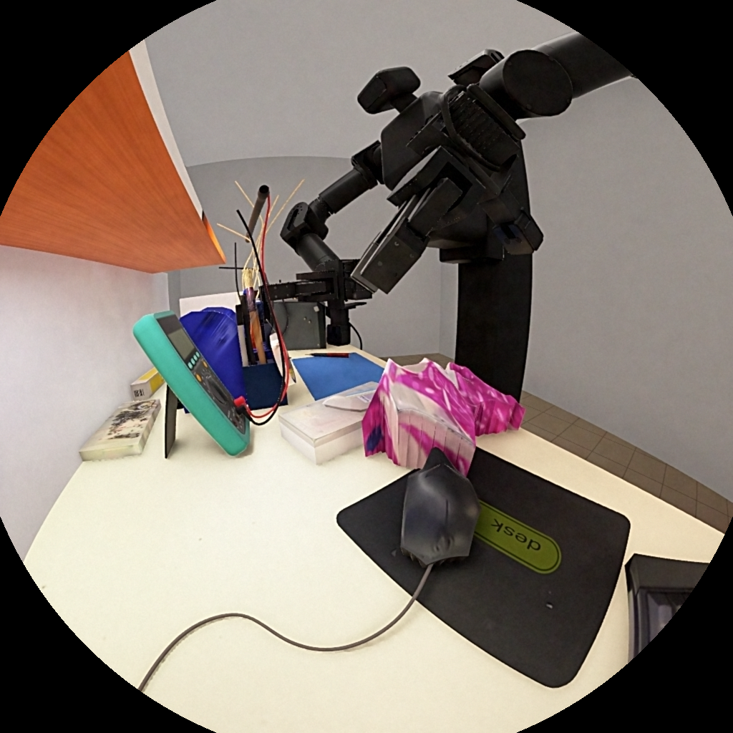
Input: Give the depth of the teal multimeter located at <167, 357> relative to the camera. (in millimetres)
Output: 222mm
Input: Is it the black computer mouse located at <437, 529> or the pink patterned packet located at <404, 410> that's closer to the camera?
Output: the black computer mouse
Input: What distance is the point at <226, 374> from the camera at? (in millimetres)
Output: 401mm
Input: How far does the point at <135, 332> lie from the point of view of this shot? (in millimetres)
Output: 201mm
